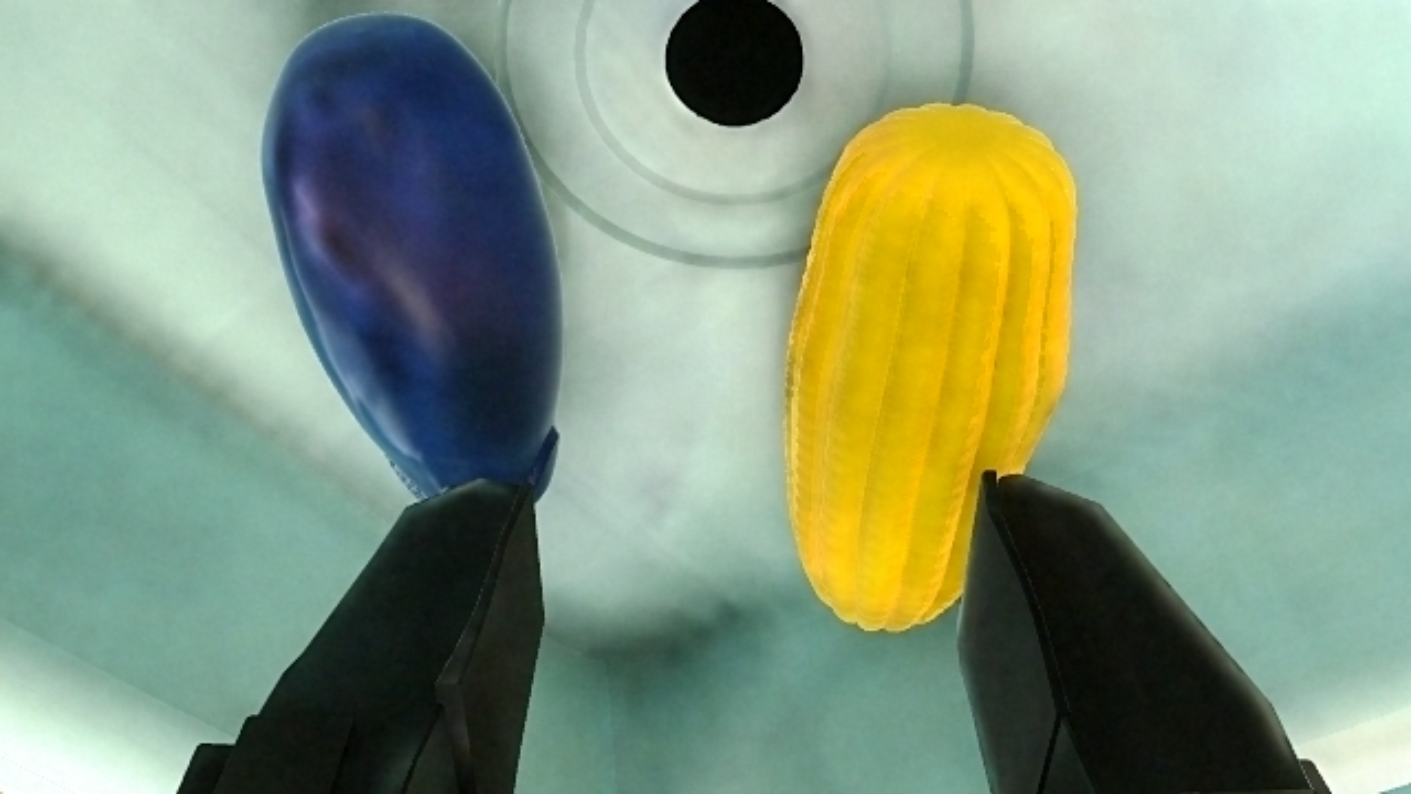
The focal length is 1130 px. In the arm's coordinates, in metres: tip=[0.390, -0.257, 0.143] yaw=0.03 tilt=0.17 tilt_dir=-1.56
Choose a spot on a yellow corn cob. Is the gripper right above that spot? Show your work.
Yellow corn cob: pixel (951, 226)
Going straight down, the gripper lands at: (742, 314)
Gap right in the image ~ 0.021 m
Gap up in the image ~ 0.035 m
Image right, in the arm's axes = (cos(yaw), sin(yaw)) = (cos(0.03), sin(0.03)) = (1.000, 0.030)
Image up, in the arm's axes = (-sin(yaw), cos(yaw)) = (-0.030, 1.000)
Move = gap right * image right + gap up * image up = 0.021 * (1.000, 0.030) + 0.035 * (-0.030, 1.000) = (0.020, 0.036) m
Goal = tip + move = (0.390, -0.257) + (0.020, 0.036) = (0.410, -0.221) m
Distance to move = sqrt(0.020**2 + 0.036**2) = 0.041 m
Lined up (within 0.02 m)? 0.041 >= 0.02, so no
